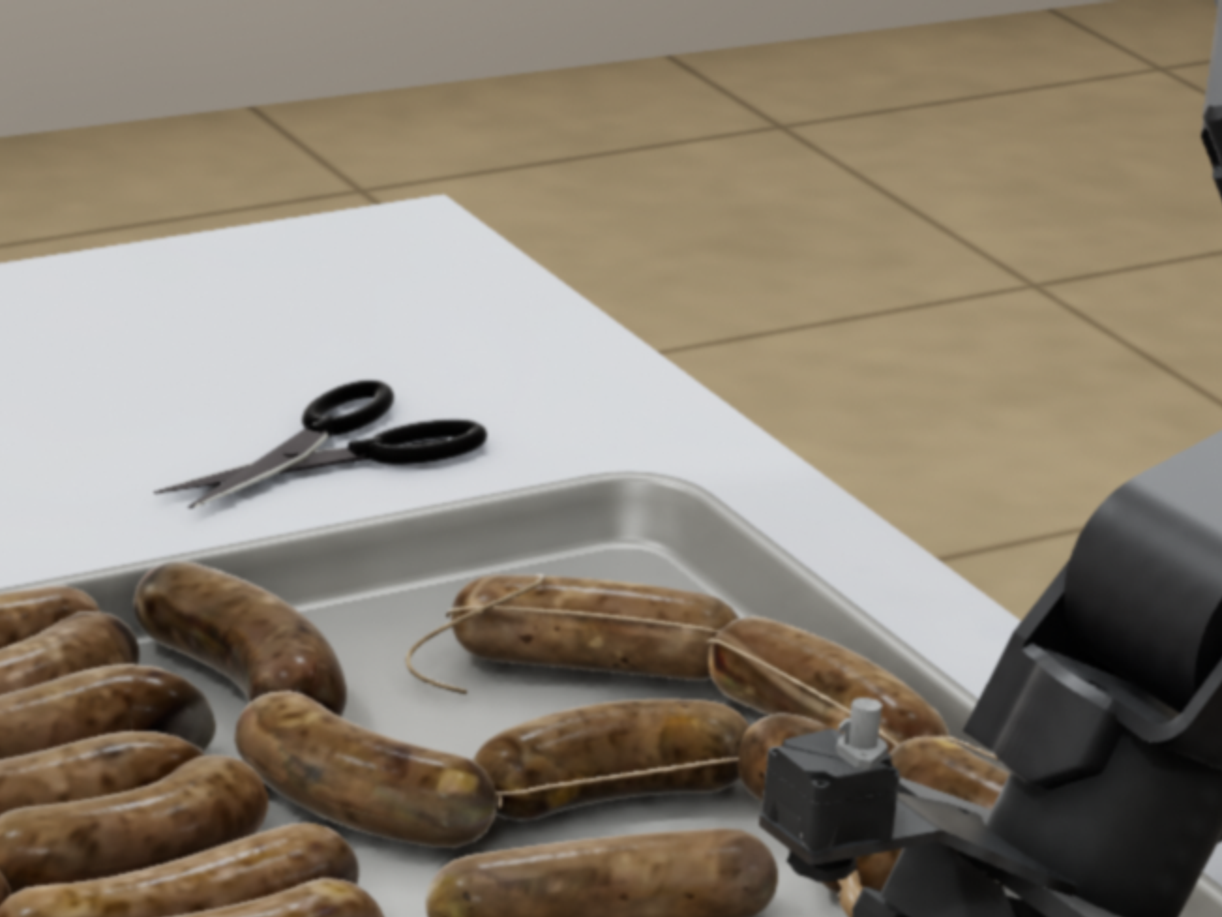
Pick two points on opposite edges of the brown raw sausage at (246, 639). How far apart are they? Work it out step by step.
Physical span ≈ 3.4 cm
Edges: (224, 674), (275, 594)
Span in the image = sqrt((275 - 224)^2 + (674 - 594)^2) = 95 px
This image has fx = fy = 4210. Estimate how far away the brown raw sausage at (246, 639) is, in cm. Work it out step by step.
Distance = focal length * physical span / span in the image = 4210 * 3.4 / 95 = 150.7 cm
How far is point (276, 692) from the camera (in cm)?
140.6
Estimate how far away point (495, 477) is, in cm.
164.4
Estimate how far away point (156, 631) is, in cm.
148.0
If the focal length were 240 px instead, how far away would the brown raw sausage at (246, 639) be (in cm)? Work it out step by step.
Distance = focal length * physical span / span in the image = 240 * 3.4 / 95 = 8.6 cm
